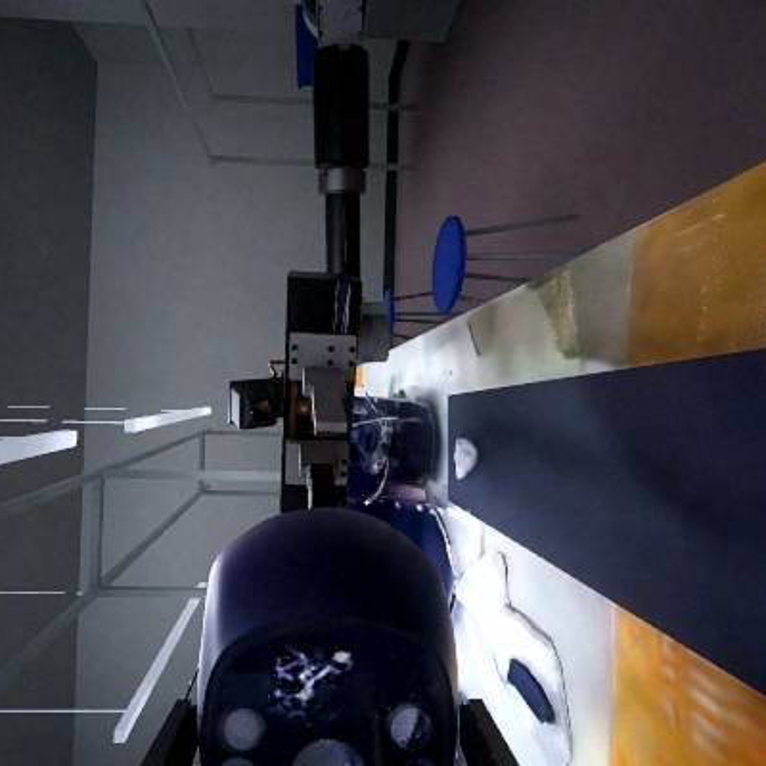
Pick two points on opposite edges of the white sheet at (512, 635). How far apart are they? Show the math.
True span: about 12.6 cm
Opposite edges: (475, 563), (570, 745)
Span in pixels = sqrt((570 - 475)^2 + (745 - 563)^2) = 205 px
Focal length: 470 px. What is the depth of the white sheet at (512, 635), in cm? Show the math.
Depth = focal length * true span / span in pixels = 470 * 12.6 / 205 = 28.9 cm
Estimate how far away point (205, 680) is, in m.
0.127
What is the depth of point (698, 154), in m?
1.070
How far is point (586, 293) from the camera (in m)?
0.229
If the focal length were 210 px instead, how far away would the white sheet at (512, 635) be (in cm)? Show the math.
Depth = focal length * true span / span in pixels = 210 * 12.6 / 205 = 12.9 cm
